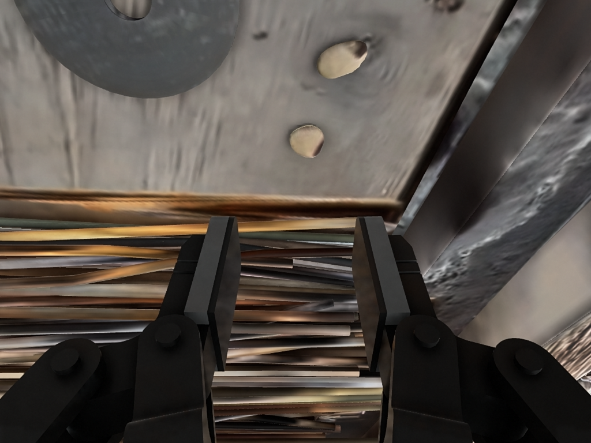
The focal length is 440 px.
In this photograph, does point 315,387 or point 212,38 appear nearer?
point 212,38

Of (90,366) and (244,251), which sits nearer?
(90,366)

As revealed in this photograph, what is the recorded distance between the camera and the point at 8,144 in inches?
9.71

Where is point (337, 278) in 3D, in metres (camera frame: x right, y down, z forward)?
(0.026, 0.036, 0.279)

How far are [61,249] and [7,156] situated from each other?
0.06m

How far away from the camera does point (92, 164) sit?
0.847ft

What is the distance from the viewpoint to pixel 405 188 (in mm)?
279

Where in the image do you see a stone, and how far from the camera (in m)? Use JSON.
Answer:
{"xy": [353, 52], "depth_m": 0.207}

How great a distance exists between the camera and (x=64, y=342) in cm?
8.8

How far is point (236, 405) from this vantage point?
1.028 ft

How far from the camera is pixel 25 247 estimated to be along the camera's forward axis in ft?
0.84

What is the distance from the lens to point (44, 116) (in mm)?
235

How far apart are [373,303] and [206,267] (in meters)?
0.04

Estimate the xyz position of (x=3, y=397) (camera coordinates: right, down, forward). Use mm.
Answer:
(-52, 31, 79)

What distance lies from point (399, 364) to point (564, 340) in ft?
0.71

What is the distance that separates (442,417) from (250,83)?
0.19 meters

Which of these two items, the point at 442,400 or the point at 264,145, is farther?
the point at 264,145

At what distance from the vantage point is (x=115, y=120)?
0.24 meters
